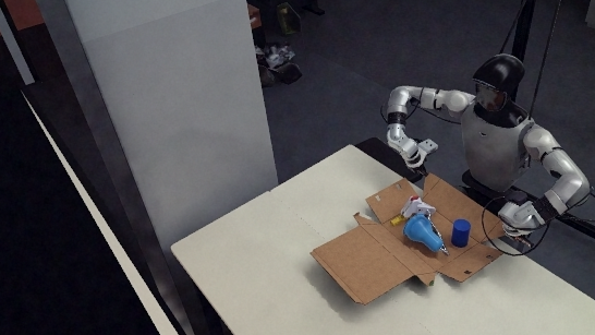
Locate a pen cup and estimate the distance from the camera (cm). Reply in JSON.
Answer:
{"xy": [457, 237], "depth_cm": 152.9}

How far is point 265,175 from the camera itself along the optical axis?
6.103ft

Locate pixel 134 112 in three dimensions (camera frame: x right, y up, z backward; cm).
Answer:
(-47.7, 15.9, -146.2)

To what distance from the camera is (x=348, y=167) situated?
190.4 cm

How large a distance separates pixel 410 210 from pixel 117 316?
1.567 metres

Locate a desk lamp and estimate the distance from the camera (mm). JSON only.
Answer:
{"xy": [426, 236], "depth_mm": 1521}

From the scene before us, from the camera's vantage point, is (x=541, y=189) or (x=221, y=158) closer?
(x=221, y=158)

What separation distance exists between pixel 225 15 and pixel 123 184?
0.739m

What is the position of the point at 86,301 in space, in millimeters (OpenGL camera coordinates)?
(-1046, -664, -2492)

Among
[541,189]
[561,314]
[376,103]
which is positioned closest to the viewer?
[561,314]

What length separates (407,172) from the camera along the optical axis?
247.9 centimetres

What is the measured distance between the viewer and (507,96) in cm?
139.7

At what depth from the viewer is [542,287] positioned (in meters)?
1.417

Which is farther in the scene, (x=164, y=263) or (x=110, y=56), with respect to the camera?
(x=164, y=263)

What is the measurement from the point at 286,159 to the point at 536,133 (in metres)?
1.961

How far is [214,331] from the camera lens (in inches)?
75.01

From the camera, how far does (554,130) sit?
3.222 meters

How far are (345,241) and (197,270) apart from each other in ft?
1.551

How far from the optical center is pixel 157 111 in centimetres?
150.1
